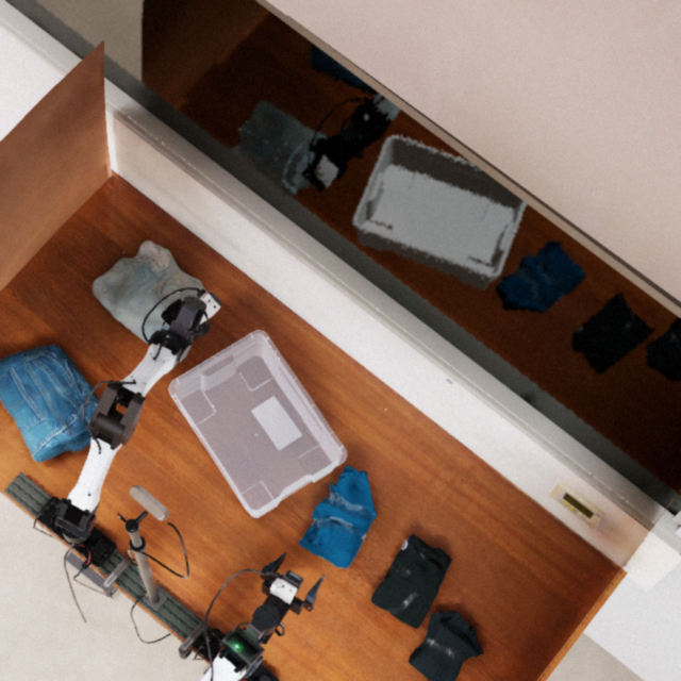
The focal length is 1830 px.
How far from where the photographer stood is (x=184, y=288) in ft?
14.278

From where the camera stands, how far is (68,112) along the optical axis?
4.085 metres

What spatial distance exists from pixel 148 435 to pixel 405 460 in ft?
2.063

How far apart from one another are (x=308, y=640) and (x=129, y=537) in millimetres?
490

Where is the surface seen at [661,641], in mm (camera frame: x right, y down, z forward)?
(819, 767, 4678)

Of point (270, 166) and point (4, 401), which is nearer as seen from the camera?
point (270, 166)

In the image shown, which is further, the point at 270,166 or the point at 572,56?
the point at 270,166

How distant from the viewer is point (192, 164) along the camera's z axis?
13.987 ft

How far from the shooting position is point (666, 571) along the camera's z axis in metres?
4.213

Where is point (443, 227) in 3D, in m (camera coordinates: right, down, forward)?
(0.205, -0.226, 3.662)

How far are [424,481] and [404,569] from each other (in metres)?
0.235

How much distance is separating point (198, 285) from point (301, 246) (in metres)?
0.410

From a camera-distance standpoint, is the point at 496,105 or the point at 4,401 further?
the point at 4,401

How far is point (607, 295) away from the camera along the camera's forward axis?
3394 millimetres

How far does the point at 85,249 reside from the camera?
4595 mm

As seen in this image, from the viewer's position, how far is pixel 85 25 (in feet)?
13.557

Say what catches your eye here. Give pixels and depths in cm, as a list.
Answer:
- blue folded garment (351,507): 435.4 cm
- small black folded garment (454,642): 428.9 cm
- clear plastic container (245,413): 446.8 cm

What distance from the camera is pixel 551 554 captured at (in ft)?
14.475
